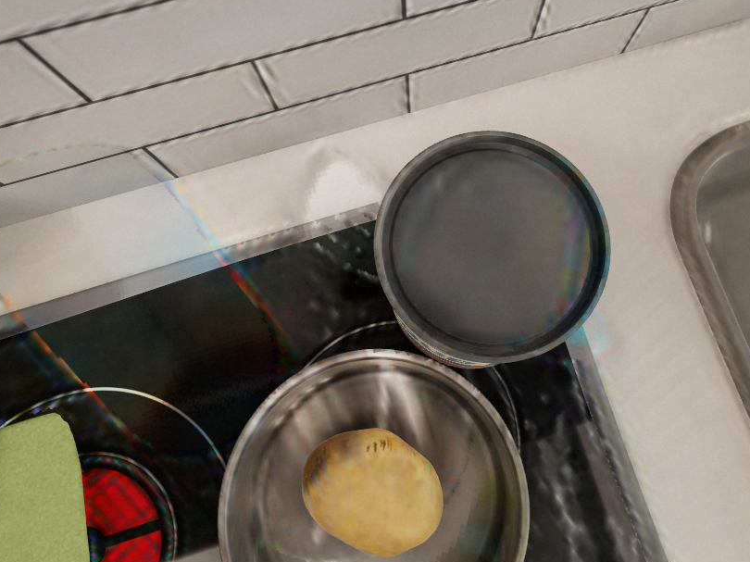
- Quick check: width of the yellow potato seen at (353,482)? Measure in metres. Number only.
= 0.047
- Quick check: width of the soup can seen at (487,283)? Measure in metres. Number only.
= 0.064
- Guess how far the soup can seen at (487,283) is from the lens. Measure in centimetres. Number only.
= 17.0
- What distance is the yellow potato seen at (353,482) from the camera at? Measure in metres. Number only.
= 0.203
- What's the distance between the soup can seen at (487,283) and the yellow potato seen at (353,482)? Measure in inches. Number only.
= 3.4
